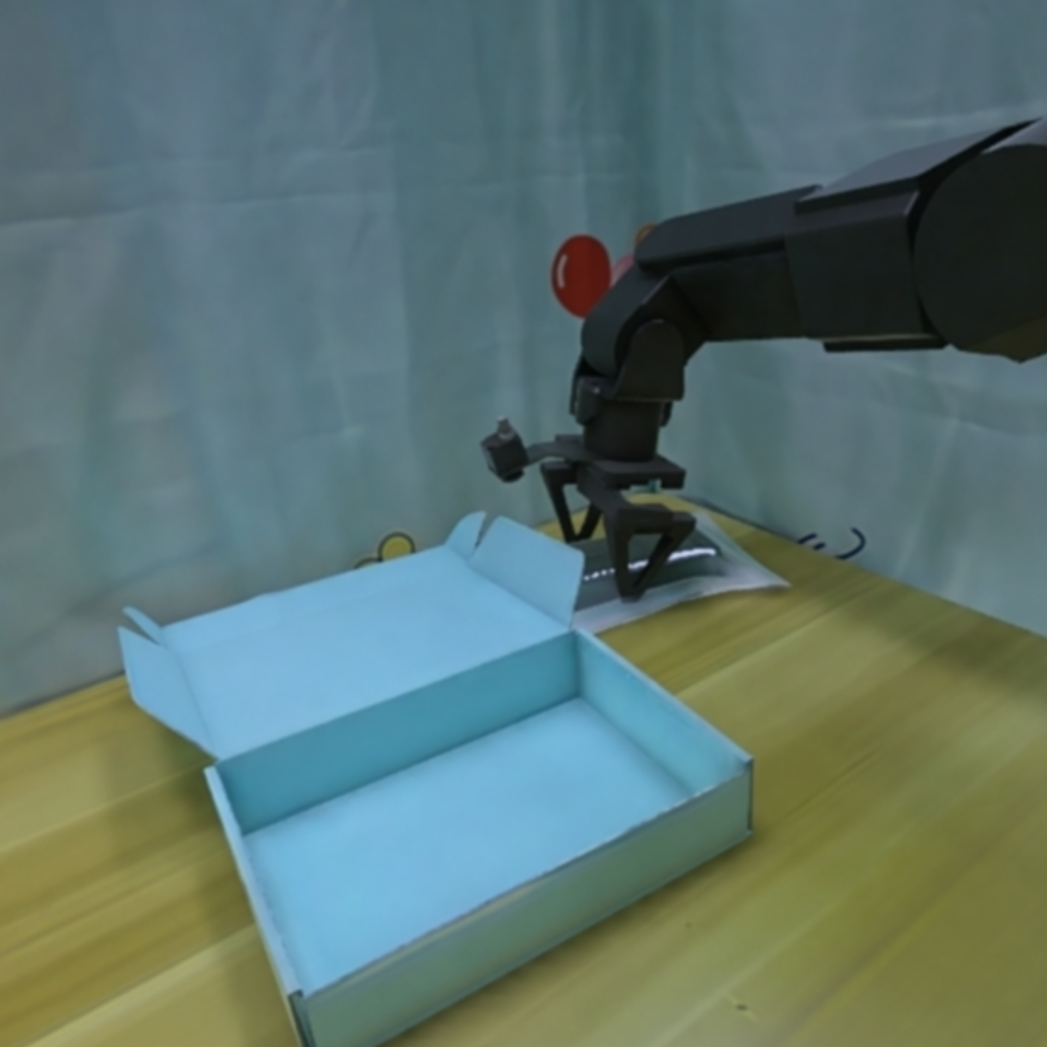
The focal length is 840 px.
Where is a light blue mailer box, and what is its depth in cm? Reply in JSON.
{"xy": [378, 874], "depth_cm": 41.2}
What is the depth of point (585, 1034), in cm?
33.3
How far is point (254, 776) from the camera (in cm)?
43.2
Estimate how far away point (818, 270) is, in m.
0.451
